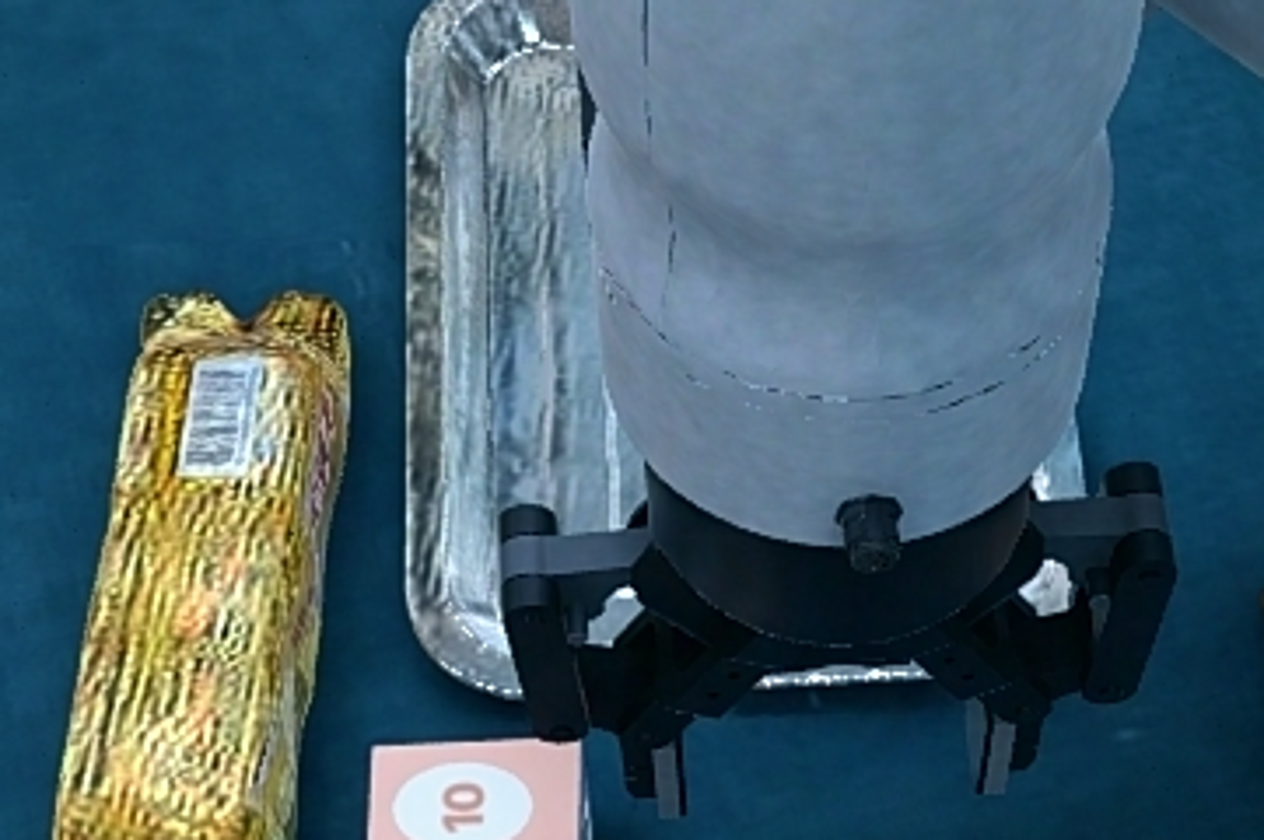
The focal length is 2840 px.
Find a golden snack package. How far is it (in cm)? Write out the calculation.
Pixel: (208, 624)
Edges: (87, 627), (314, 655)
Span in pixels = sqrt((314 - 87)^2 + (655 - 627)^2) = 229 px
True span: about 6.0 cm
Depth = focal length * true span / span in pixels = 2840 * 6.0 / 229 = 74.4 cm
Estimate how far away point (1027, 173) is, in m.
0.417
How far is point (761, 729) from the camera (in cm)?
75.9
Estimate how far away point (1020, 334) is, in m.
0.455
